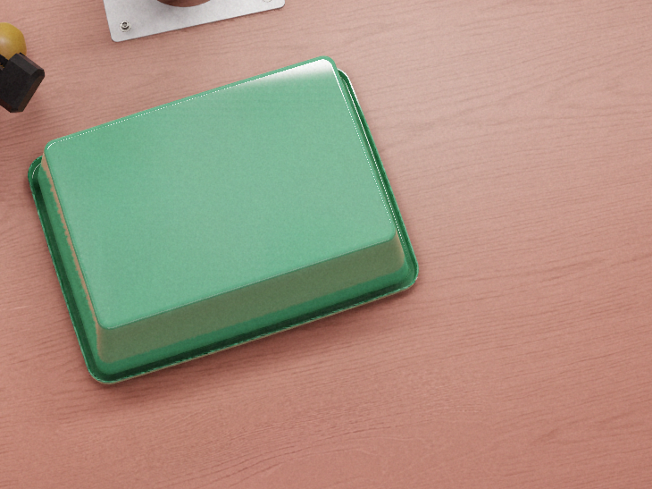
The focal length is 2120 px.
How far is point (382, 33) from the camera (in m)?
2.614
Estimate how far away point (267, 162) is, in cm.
242.9
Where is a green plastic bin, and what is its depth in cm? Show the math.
Position in the image: (226, 212)
Opposite edges: (55, 271), (383, 166)
Apparent size = sqrt((383 - 55)^2 + (271 - 166)^2) = 344 px
Physical size: about 41.2 cm
Distance = focal length * physical size / apparent size = 2120 * 41.2 / 344 = 253.9 cm
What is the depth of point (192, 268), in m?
2.392
